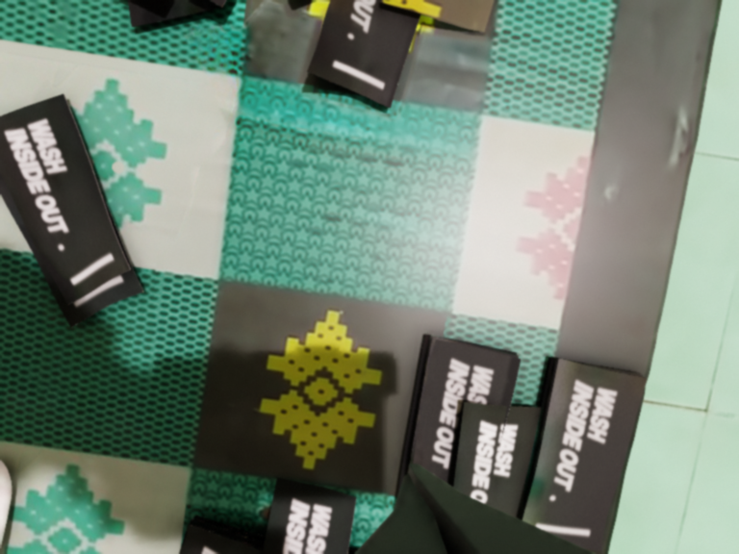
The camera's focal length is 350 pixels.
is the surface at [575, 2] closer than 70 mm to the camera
no
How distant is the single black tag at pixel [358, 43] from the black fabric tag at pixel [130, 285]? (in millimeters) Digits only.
153
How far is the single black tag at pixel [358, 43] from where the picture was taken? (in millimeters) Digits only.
159
